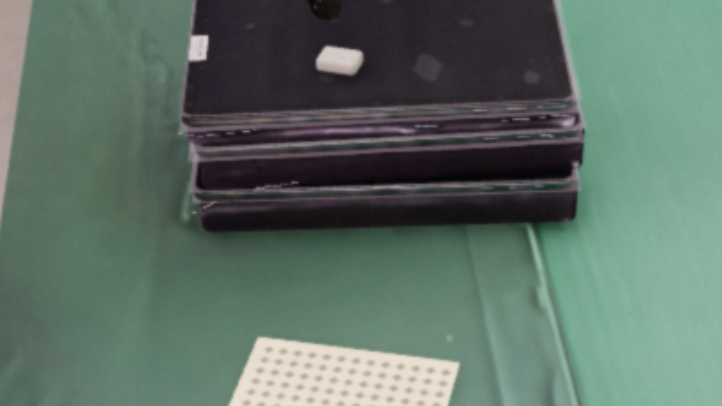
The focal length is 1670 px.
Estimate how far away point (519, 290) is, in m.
1.004
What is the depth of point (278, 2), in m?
1.118
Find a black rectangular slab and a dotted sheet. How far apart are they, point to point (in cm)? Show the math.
Black rectangular slab: at (276, 71), depth ≈ 105.1 cm
Dotted sheet: at (376, 389), depth ≈ 94.5 cm
Offset in the image plane ≈ 20.6 cm
Depth offset = 105.1 - 94.5 = 10.6 cm
Distance = sqrt(offset in the image plane^2 + depth offset^2) = sqrt(20.6^2 + 10.6^2) = 23.2 cm
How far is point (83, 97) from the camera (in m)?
1.213
